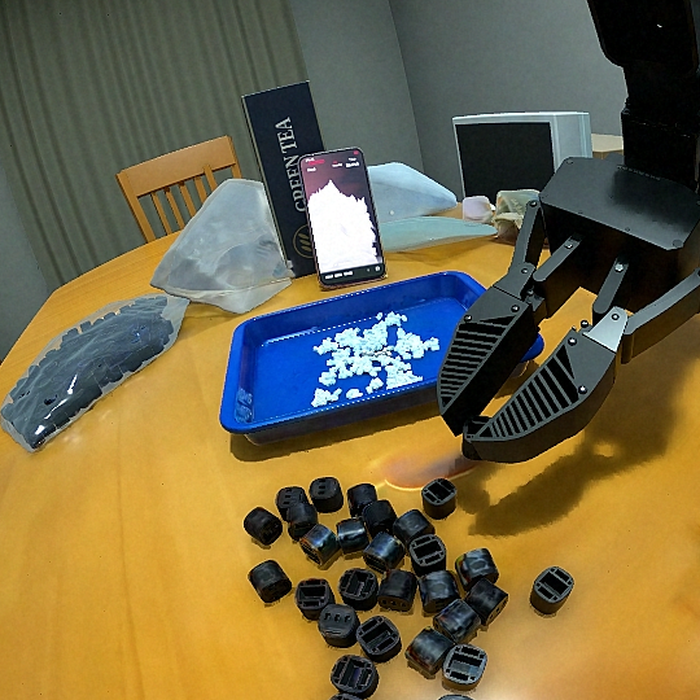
[request] How much more distant from the viewpoint is the spot at pixel 494,184 than the black housing at pixel 455,629 in inches?
[reply] 36.3 inches
[request] How much more distant from the viewpoint is the translucent bag at pixel 236,259 than the spot at pixel 655,196 in inches?
[reply] 13.2 inches
[request] How much more distant from the viewpoint is the spot at pixel 565,127 than the dark box at pixel 283,134 in inches?
[reply] 14.1 inches
[request] What's the depth to the phone at pixel 345,221 in inches?
[reply] 18.2 inches
[request] What's the z-distance of the spot at pixel 300,154 from the camera in inches?
[reply] 18.1 inches
[request] I want to know how far the dark box at pixel 283,134 is from the phone at pixel 345,221. Answer in inches.
[reply] 5.0 inches
[request] Can you measure the translucent bag at pixel 236,259 to the black housing at pixel 455,629 in inches?
[reply] 17.7 inches
[request] What's farther from the viewpoint: the spot at pixel 644,239 or the spot at pixel 573,209?
[reply] The spot at pixel 573,209
